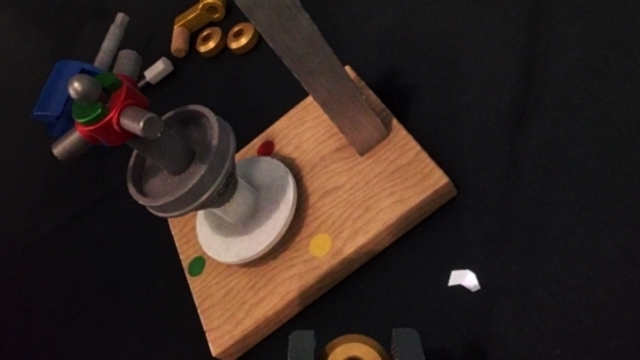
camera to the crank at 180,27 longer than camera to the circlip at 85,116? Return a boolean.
true
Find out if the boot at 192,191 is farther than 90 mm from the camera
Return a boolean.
true
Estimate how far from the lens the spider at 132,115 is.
201 mm
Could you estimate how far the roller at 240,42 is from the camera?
403 mm
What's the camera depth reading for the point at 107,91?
211 mm
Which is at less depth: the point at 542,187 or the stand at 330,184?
the point at 542,187
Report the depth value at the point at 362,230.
266 mm
